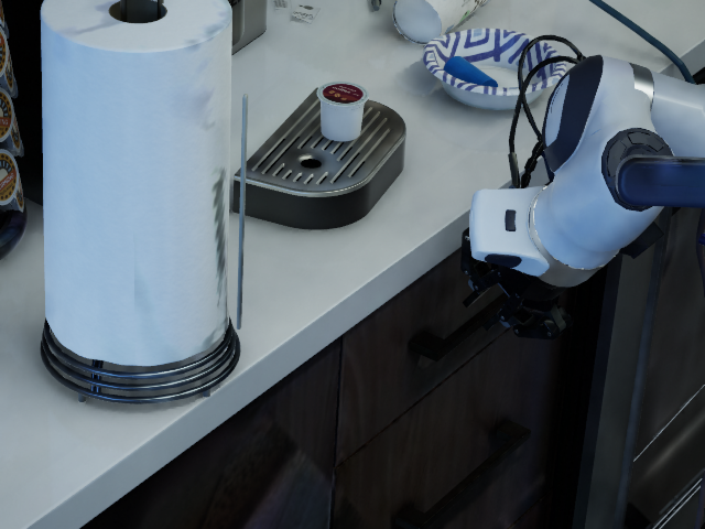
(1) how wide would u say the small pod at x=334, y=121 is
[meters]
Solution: It measures about 0.04 m.
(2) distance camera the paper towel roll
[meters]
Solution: 1.66 m or so.
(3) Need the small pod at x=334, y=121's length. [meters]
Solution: Roughly 0.06 m.
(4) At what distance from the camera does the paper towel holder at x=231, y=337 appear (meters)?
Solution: The depth is 1.85 m.
